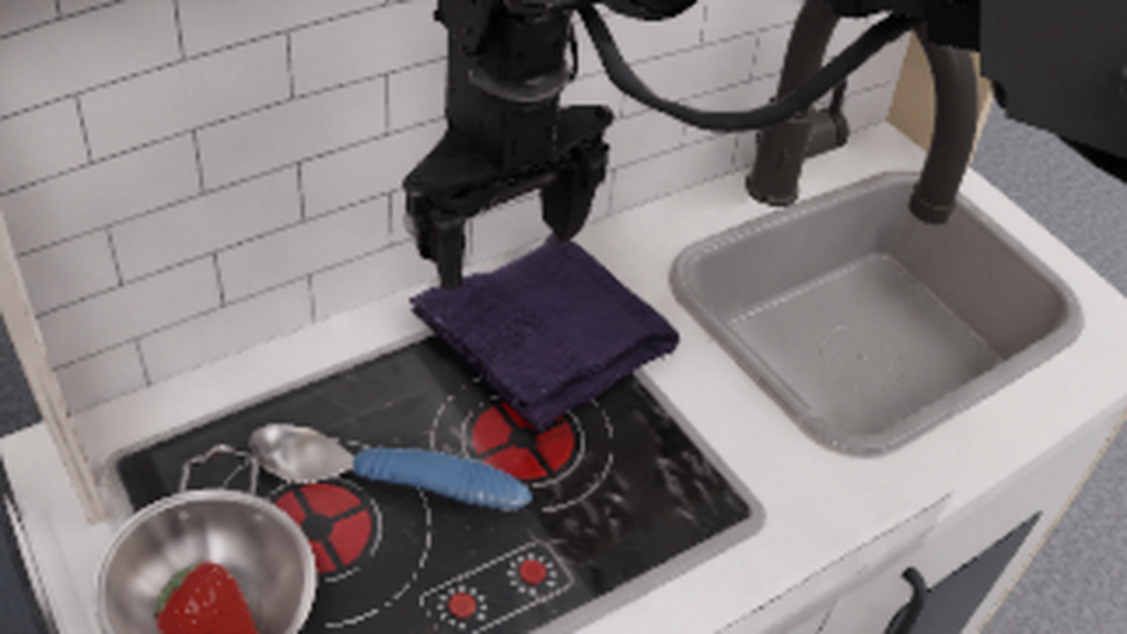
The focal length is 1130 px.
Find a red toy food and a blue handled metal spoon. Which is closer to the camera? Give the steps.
Red toy food: at (194, 607), depth ≈ 44.0 cm
Blue handled metal spoon: at (327, 460), depth ≈ 54.2 cm
Depths: 44.0 < 54.2
Closer: red toy food
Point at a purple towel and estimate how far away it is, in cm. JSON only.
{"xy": [551, 359], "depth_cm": 58.3}
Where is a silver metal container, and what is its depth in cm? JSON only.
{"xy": [278, 562], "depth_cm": 49.3}
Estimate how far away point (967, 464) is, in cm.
57.4
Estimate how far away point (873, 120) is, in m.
0.786
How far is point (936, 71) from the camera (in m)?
0.548
